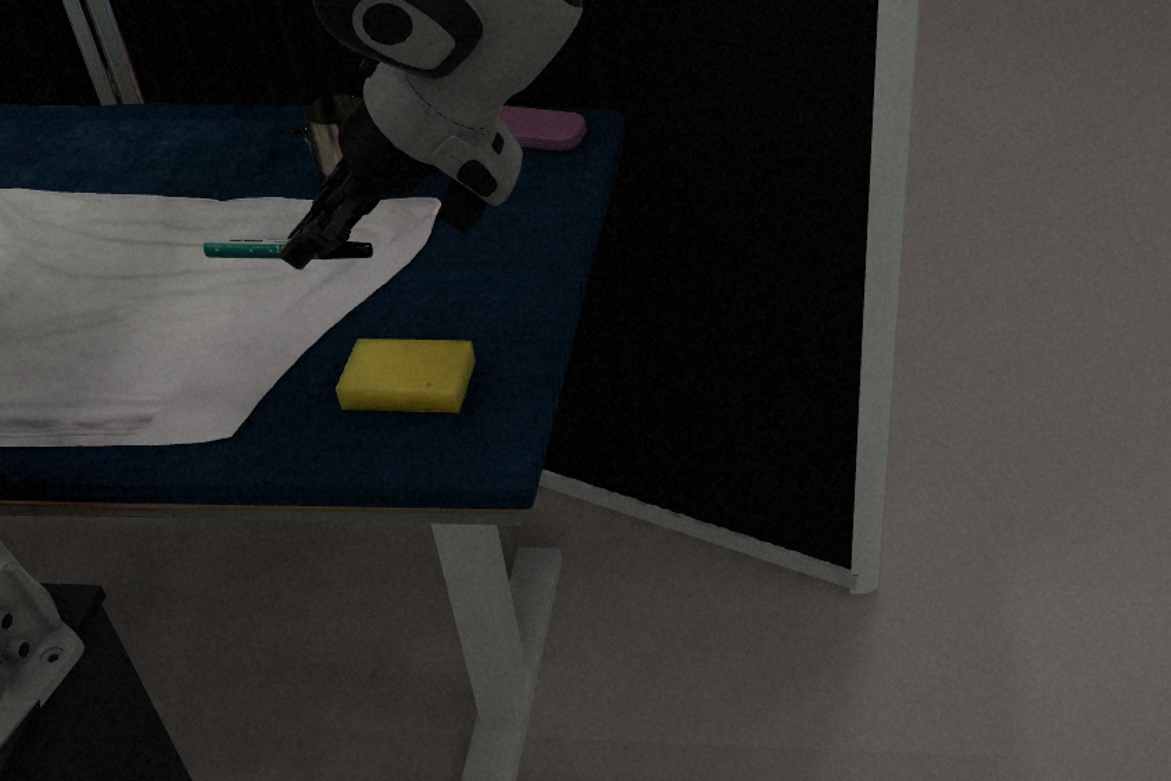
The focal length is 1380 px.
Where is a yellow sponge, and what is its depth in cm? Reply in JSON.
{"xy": [429, 364], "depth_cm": 119.0}
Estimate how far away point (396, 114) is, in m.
1.002
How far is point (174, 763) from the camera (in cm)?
119.2
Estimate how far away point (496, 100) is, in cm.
100.4
